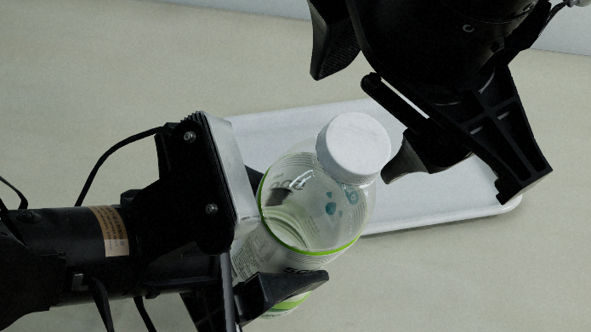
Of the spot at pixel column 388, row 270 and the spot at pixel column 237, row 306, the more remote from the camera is the spot at pixel column 388, row 270.
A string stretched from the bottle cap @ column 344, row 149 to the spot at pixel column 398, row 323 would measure 262 millimeters.
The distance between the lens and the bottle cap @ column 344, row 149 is 549 millimeters.
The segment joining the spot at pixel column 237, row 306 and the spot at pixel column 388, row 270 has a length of 224 millimeters.
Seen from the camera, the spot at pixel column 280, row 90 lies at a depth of 1042 millimeters.
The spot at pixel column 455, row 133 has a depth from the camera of 438 millimeters.
